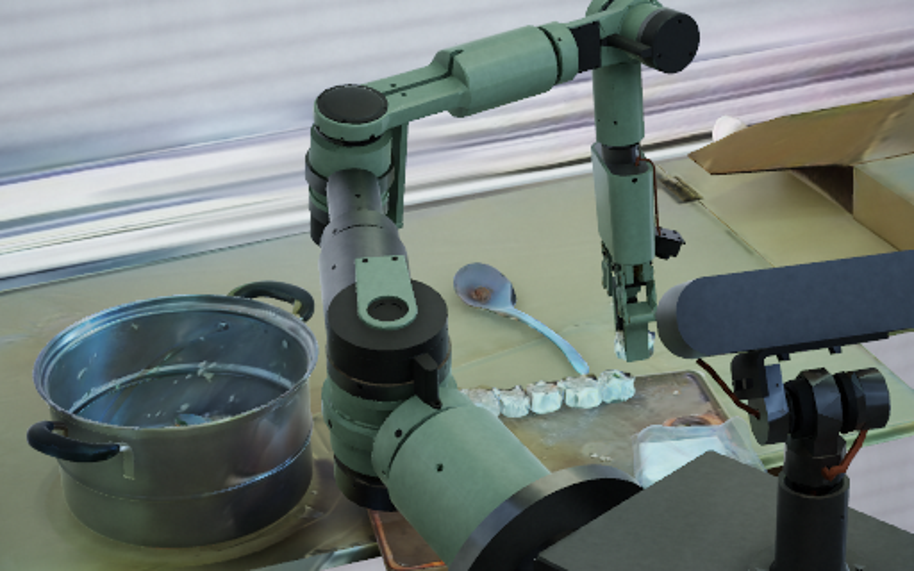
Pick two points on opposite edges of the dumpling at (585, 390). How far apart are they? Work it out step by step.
Real span ~ 3.7 cm
Edges: (562, 393), (599, 389)
Apparent span = sqrt((599 - 562)**2 + (393 - 389)**2) = 37 px
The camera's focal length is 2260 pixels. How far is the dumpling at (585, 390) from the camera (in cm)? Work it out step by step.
Distance from the camera = focal length * real span / apparent span = 2260 * 3.7 / 37 = 226.0 cm
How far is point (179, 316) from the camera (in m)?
2.207
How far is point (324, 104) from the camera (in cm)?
190.6
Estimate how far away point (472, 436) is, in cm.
151.1
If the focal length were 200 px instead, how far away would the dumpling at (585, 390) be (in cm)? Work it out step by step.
Distance from the camera = focal length * real span / apparent span = 200 * 3.7 / 37 = 20.0 cm
